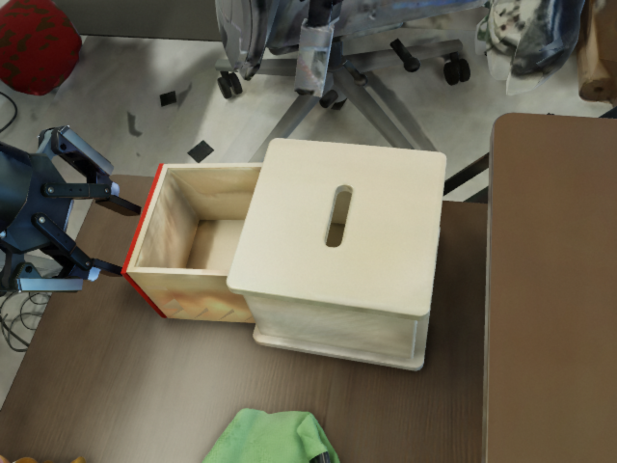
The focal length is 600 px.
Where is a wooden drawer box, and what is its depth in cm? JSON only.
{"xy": [216, 227], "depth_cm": 60.0}
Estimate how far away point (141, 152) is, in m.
1.607
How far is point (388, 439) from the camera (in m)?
0.481
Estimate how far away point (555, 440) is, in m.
0.347
